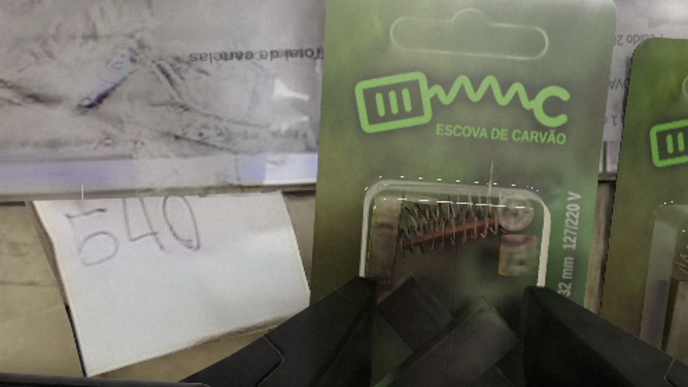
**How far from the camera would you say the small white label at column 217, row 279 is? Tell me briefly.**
It's roughly 150 millimeters from the lens.

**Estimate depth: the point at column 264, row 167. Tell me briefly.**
Looks like 144 millimeters.

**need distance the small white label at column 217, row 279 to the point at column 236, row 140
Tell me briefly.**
That's roughly 35 millimeters.

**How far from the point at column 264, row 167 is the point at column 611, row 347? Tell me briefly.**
The distance is about 94 millimeters.

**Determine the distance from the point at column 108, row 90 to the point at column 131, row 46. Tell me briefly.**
Somewhere around 12 millimeters.

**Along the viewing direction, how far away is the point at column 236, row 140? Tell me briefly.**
That's 145 millimeters.

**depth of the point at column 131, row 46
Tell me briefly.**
The camera is 146 millimeters from the point at column 131, row 46.

